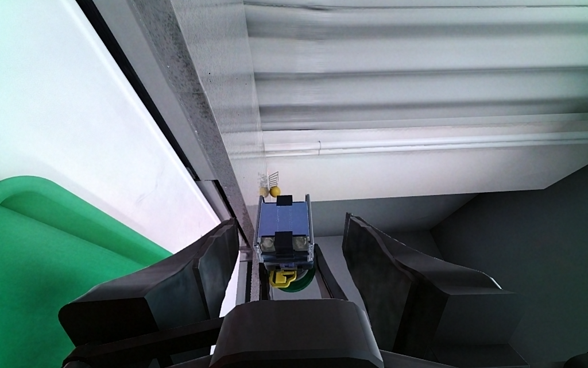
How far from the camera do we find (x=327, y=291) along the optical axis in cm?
14.4

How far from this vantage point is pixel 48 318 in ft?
0.542

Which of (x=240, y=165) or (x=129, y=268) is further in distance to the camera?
(x=240, y=165)

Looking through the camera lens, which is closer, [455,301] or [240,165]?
[455,301]

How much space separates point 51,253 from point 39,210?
0.042 m

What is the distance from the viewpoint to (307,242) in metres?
0.100

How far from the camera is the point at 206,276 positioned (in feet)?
0.253

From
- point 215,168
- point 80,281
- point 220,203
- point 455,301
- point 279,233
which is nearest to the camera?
point 455,301

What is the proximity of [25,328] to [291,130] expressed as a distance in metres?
1.045

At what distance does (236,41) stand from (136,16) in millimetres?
357

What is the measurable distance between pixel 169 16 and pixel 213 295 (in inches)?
10.98

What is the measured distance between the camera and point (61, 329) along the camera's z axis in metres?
0.174

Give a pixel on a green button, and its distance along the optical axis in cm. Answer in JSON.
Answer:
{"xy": [290, 264], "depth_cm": 11.0}

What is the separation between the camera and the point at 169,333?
4.3cm

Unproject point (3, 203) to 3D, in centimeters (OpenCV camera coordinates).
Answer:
(-20.3, 1.4, 14.0)

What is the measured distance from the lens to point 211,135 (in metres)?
0.343

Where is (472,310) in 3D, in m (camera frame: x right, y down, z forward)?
(0.043, 0.030, 0.048)

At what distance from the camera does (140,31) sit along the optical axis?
237mm
